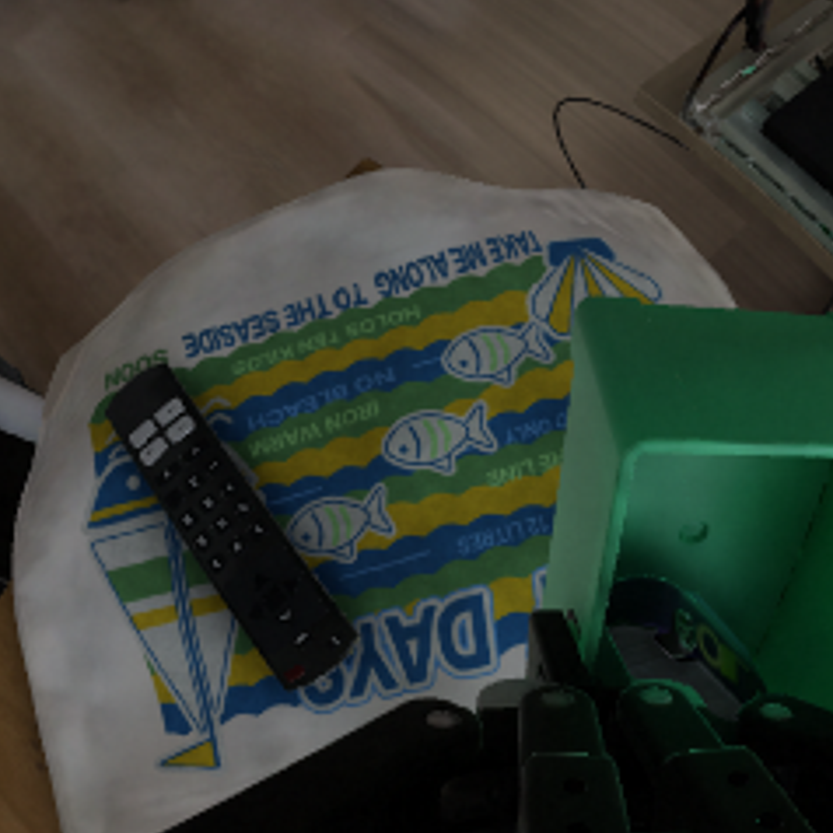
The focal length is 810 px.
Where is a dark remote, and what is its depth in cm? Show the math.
Pixel: (197, 484)
Edge pixels: (192, 552), (261, 503)
Apparent size = sqrt((261 - 192)**2 + (552 - 503)**2) = 85 px
Physical size ~ 3.5 cm
Depth = focal length * physical size / apparent size = 810 * 3.5 / 85 = 33.4 cm
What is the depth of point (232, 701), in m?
0.325
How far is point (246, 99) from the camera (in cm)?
145.9
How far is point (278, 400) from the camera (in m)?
0.343
